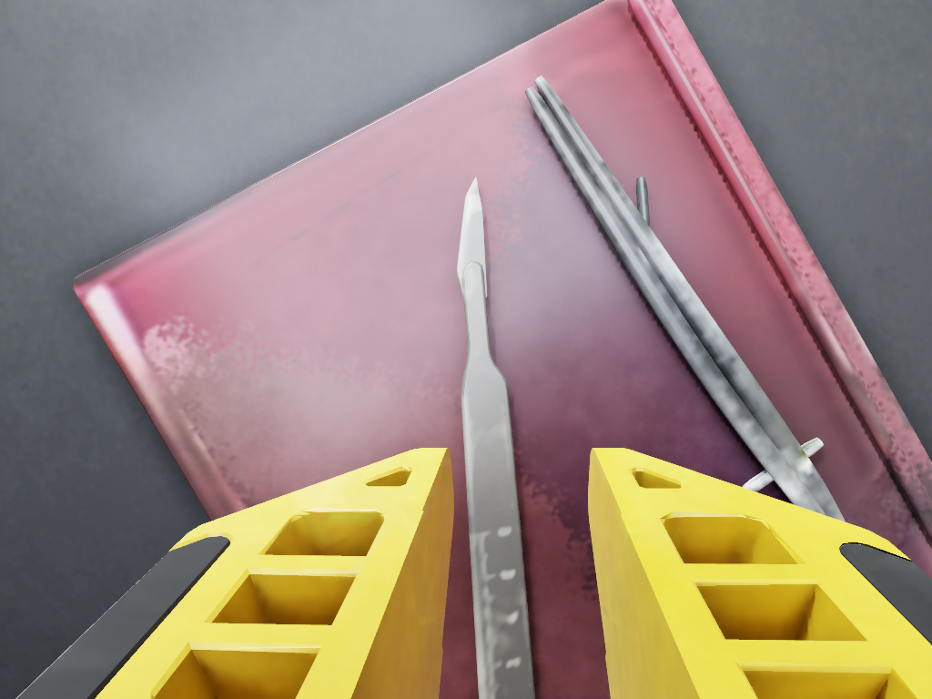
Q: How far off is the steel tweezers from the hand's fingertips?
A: 64 millimeters
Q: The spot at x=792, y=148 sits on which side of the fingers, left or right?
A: right
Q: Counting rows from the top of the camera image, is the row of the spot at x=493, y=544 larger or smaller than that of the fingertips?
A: larger
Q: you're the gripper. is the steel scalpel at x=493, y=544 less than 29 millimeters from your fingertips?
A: no
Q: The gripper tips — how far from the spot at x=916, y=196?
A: 131 millimeters
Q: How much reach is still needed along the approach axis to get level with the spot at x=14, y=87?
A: 79 millimeters
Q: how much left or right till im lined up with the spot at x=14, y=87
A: 115 millimeters left
